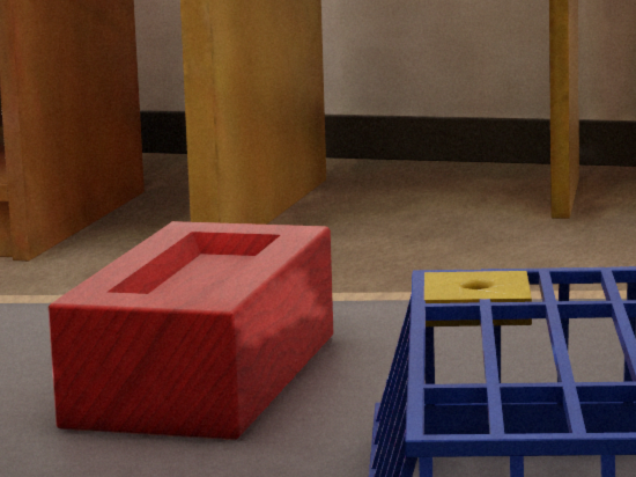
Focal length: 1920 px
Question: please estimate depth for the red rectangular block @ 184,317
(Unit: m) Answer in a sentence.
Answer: The camera is 0.6 meters from the red rectangular block @ 184,317.

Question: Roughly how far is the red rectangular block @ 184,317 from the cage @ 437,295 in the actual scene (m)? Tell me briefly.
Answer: roughly 0.1 meters

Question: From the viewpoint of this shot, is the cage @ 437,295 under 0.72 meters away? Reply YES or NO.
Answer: YES

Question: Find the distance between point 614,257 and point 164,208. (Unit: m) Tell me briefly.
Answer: ~0.5 meters

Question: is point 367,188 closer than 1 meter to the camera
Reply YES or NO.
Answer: NO

